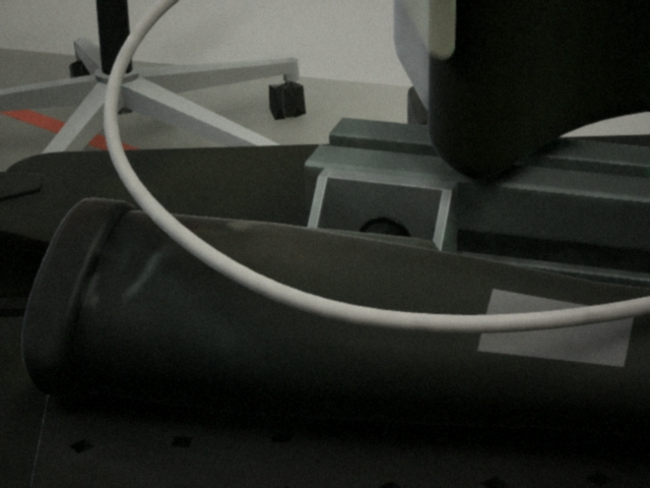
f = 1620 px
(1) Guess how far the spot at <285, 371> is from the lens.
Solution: The depth is 39.4cm.
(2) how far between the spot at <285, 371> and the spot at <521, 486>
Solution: It's about 6.3cm.
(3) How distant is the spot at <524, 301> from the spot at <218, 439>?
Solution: About 8.6cm apart.
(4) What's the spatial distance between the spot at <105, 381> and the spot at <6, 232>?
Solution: roughly 6.7cm
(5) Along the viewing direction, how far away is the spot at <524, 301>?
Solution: The depth is 39.1cm.
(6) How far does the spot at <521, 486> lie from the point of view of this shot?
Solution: 39.0cm or so.
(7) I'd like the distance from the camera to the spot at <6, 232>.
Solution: Looks like 45.5cm.
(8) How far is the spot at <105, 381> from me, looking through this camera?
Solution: Somewhere near 41.0cm.
